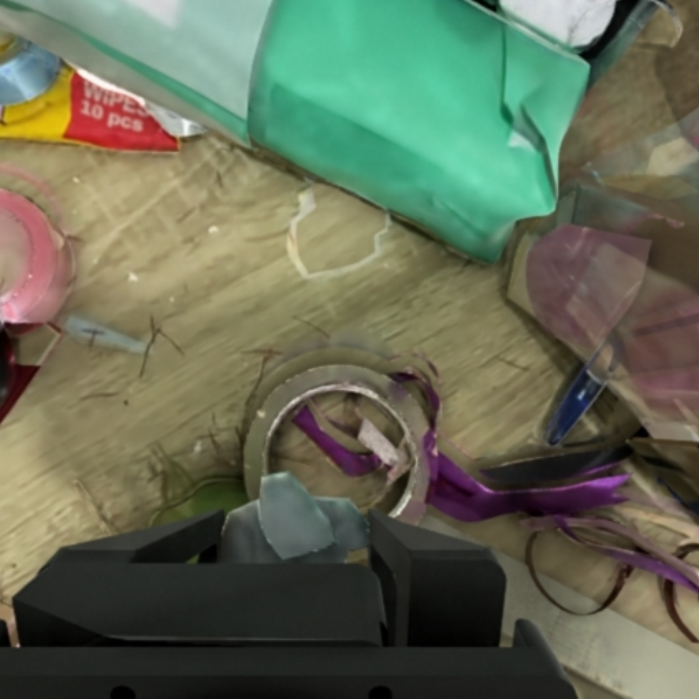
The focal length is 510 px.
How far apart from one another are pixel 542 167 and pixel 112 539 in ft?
0.66

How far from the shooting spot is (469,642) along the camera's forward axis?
0.346ft

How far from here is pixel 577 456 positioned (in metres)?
0.25

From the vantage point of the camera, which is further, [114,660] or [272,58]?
[272,58]

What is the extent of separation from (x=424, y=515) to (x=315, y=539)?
0.10m

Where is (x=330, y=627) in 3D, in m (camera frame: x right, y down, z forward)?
(-0.003, 0.048, 0.082)

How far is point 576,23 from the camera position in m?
0.25

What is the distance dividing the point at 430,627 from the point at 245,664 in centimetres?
4.6

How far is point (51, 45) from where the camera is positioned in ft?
0.76

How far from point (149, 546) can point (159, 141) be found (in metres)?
0.24

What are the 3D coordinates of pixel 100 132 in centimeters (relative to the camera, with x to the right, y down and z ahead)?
(-13.4, -11.5, 28.0)

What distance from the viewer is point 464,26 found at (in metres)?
0.22

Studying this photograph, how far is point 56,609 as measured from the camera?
88 millimetres

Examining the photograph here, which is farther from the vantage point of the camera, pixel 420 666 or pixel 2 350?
pixel 2 350

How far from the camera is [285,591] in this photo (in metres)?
0.09

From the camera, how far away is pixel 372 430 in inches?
9.74

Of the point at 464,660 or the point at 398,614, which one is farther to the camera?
the point at 398,614
